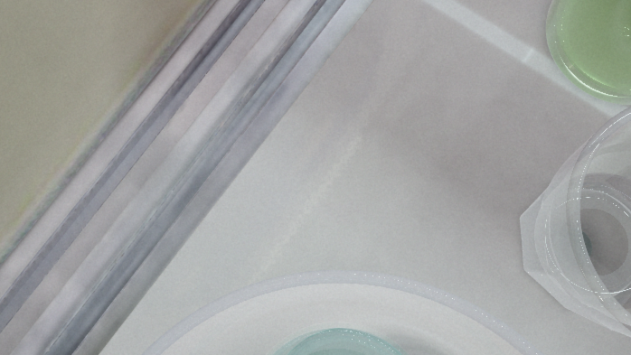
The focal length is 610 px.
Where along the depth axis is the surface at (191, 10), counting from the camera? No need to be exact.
28 cm
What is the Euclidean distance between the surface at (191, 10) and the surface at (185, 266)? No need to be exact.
12 cm
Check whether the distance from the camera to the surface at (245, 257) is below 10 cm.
No
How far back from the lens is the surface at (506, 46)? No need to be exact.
23 cm
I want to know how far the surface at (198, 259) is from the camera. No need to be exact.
22 cm
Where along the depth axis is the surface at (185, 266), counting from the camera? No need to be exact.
22 cm
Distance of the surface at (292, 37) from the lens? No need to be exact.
25 cm
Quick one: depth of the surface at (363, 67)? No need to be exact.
23 cm
